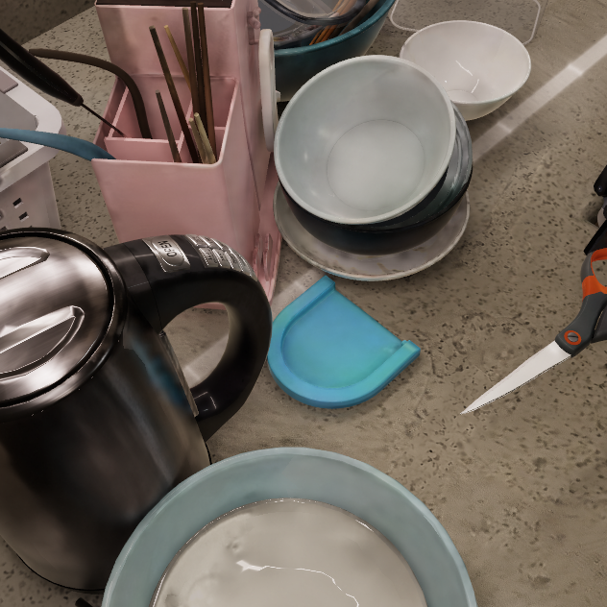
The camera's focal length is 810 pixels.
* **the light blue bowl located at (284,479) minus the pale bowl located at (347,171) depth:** -178 mm
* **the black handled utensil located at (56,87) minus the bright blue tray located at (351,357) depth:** -143 mm
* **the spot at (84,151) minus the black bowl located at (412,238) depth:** -93 mm
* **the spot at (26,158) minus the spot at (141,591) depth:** 141 mm
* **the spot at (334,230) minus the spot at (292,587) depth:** 119 mm
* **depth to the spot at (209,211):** 611 mm
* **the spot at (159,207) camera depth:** 614 mm
